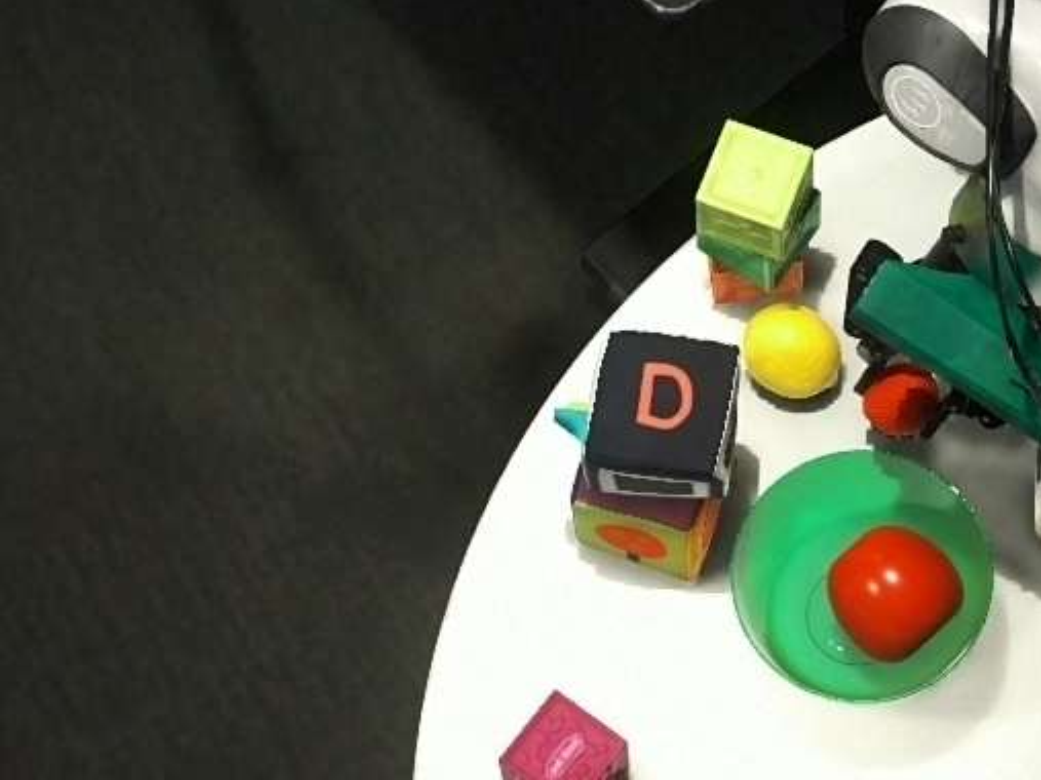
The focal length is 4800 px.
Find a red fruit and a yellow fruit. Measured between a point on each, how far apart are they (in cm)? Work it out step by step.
Red fruit: pixel (877, 586), depth ≈ 275.2 cm
Yellow fruit: pixel (781, 360), depth ≈ 283.0 cm
Offset across the image ≈ 14.0 cm
Depth offset = 283.0 − 275.2 = 7.8 cm
Distance = √(offset across the image² + depth offset²) = √(14.0² + 7.8²) = 16.0 cm
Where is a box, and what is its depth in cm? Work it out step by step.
Pixel: (635, 417)
Edge pixels: (564, 408), (736, 420)
Size in pixels = √((736 − 564)² + (420 − 408)²) = 172 px
Physical size ≈ 9.8 cm
Depth = focal length × physical size / size in pixels = 4800 × 9.8 / 172 = 273.5 cm
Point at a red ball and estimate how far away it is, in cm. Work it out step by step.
Pixel: (898, 391)
Edge pixels: (875, 380), (927, 420)
Size in pixels = √((927 − 875)² + (420 − 380)²) = 66 px
Physical size ≈ 3.9 cm
Depth = focal length × physical size / size in pixels = 4800 × 3.9 / 66 = 283.6 cm
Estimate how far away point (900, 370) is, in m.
2.78
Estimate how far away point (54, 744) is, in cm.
357.6
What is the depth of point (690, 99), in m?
3.74
